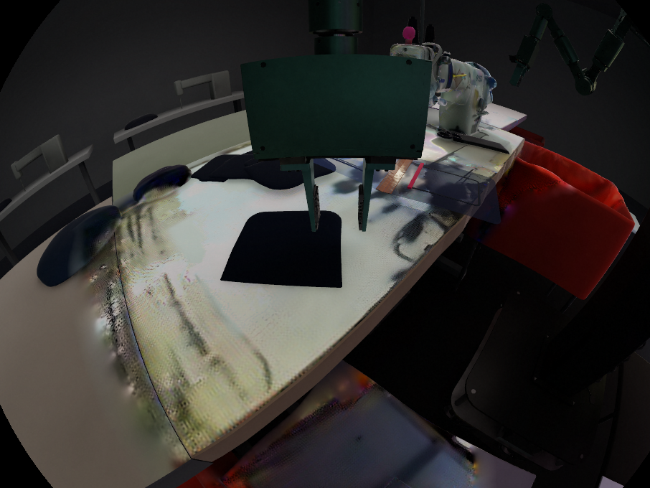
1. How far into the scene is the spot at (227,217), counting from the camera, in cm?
35.7 cm
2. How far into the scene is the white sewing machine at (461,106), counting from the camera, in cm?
62.4 cm
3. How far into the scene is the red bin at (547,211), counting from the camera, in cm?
63.6 cm
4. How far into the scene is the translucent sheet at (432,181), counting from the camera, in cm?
41.6 cm
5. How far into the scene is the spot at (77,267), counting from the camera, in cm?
28.0 cm
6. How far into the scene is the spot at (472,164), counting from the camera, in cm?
49.4 cm
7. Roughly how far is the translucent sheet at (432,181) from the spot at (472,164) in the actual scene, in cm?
17.7 cm
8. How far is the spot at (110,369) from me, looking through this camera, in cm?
17.4 cm
